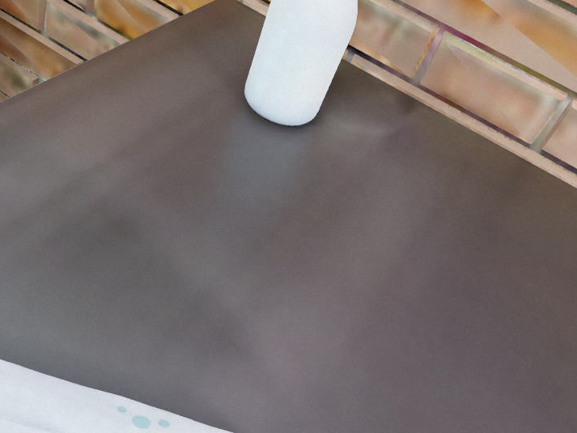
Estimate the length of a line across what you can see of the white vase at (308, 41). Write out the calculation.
Real size ≈ 6.2 cm
Endpoints: (263, 28), (343, 52)
Size in pixels = √((343 - 263)² + (52 - 28)²) = 84 px
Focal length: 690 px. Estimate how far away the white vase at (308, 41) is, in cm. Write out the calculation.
Distance from the camera = focal length · real size / size in pixels = 690 · 6.2 / 84 = 50.9 cm
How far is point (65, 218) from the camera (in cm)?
40.0
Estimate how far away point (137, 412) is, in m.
0.282
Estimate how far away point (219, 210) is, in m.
0.443
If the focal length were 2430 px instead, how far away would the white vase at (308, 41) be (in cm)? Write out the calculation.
Distance from the camera = focal length · real size / size in pixels = 2430 · 6.2 / 84 = 179.4 cm
